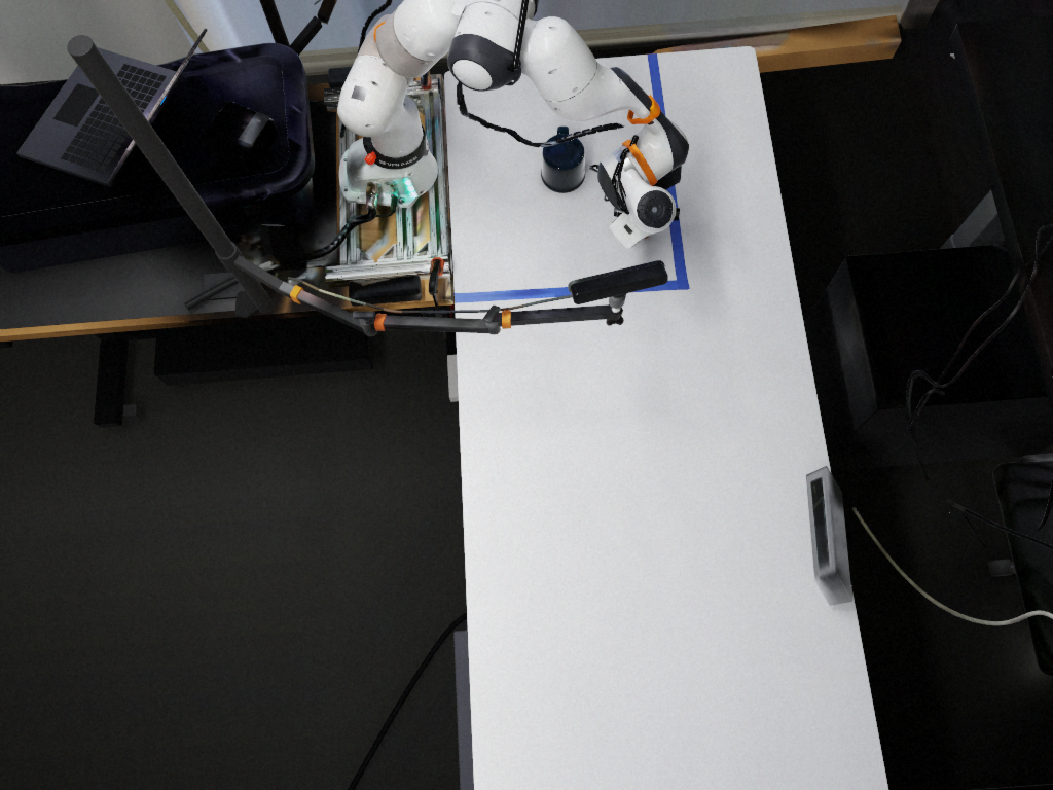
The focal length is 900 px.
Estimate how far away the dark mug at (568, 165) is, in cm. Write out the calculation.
Physical span ≈ 9.6 cm
Edge pixels: (542, 167), (585, 164)
Span in pixels = √((585 - 542)² + (167 - 164)²) = 43 px
Depth = focal length × physical span / span in pixels = 900 × 9.6 / 43 = 200.9 cm
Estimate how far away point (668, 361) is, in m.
1.935
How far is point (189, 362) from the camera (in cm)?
252.1
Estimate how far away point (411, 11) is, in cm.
149.5
